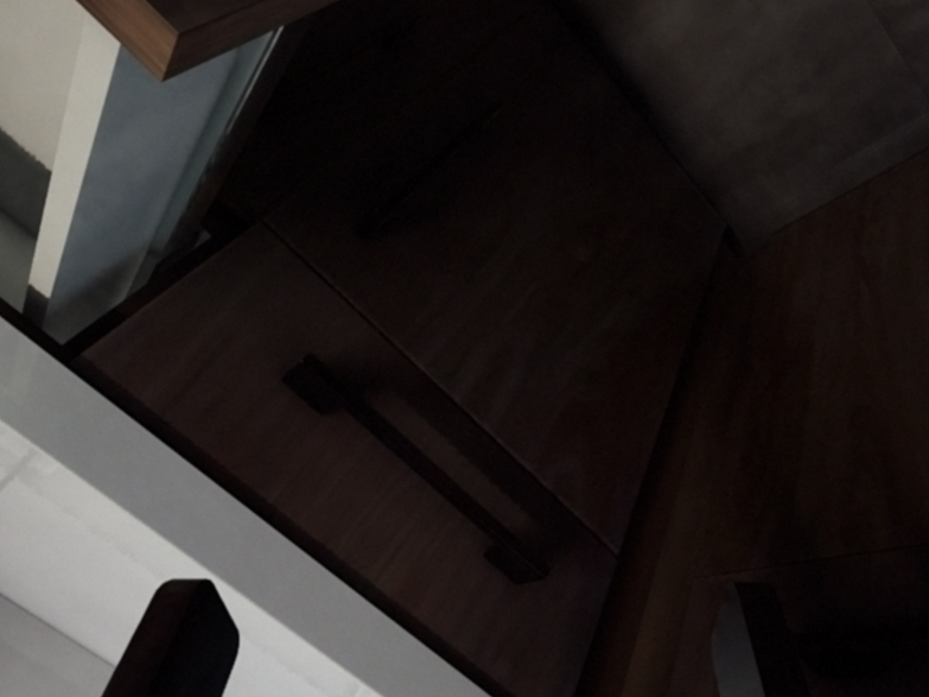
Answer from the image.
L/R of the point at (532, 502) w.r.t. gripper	right
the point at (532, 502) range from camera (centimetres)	49.7
